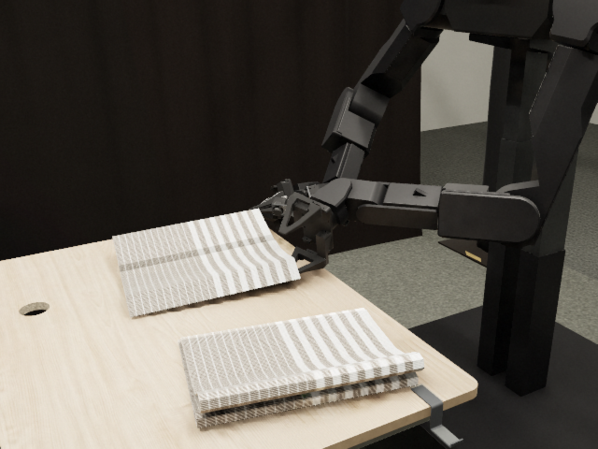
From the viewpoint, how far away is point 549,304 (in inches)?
56.12

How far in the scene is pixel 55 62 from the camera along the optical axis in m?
2.16

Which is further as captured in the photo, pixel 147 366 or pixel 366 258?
pixel 366 258

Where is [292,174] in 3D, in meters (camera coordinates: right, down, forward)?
(-0.025, -0.206, 2.669)

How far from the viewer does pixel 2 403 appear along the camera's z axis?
0.87 m

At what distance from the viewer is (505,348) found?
1554 mm

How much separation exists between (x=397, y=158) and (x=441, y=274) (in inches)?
22.80

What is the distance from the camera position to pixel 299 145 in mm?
2646

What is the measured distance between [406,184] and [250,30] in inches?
57.90

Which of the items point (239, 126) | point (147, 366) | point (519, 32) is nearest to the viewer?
point (147, 366)

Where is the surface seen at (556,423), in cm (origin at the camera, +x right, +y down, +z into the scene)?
(55.6, 42.8, 139.6)

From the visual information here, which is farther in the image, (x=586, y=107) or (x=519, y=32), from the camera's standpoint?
(x=519, y=32)

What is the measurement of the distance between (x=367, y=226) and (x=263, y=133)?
0.67 meters

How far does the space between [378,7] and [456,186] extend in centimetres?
171.4

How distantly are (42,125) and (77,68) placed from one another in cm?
22.8

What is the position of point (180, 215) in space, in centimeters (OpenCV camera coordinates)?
(-45.6, -3.4, 249.5)

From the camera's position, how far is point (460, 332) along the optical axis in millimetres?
1751

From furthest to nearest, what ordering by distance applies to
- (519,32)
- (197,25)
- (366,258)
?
(366,258) > (197,25) > (519,32)

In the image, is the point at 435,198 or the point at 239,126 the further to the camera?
the point at 239,126

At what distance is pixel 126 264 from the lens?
1.22 m

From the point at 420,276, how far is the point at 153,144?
1174mm

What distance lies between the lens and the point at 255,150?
8.482 ft

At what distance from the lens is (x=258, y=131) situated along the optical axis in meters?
2.58
